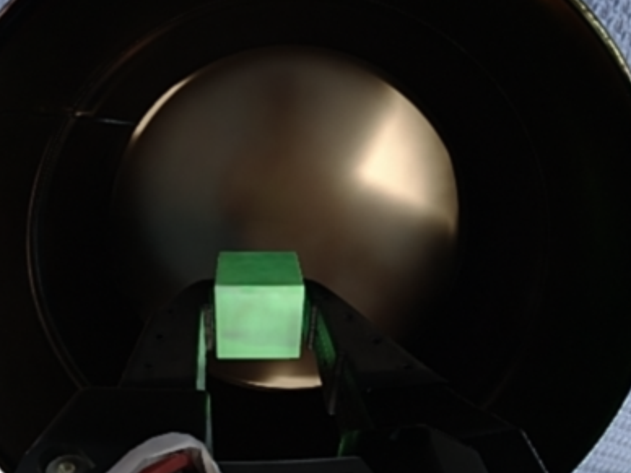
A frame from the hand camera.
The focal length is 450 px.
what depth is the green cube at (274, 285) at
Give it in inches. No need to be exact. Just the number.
4

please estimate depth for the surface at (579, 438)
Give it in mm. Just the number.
98

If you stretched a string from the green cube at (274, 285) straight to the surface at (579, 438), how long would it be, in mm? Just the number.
91

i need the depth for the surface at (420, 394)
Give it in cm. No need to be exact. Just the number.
7

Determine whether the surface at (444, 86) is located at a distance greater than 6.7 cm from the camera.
yes

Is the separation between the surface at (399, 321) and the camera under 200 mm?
yes

